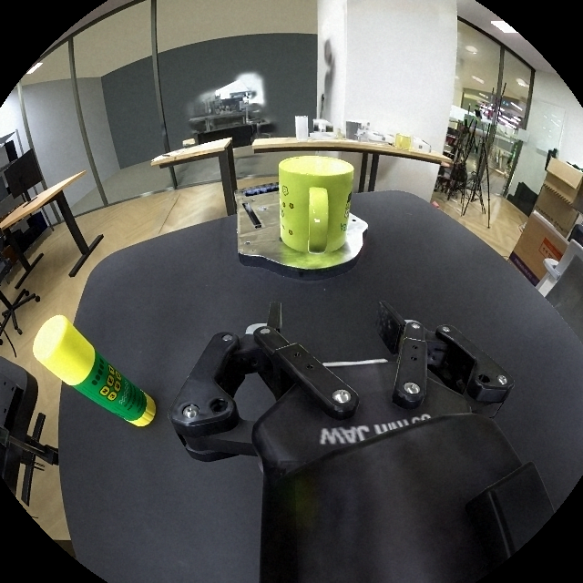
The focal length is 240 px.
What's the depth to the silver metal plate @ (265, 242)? Somewhere near 29cm.
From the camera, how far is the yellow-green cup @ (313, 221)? Roughly 21cm from the viewpoint.
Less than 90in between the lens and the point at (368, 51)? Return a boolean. True
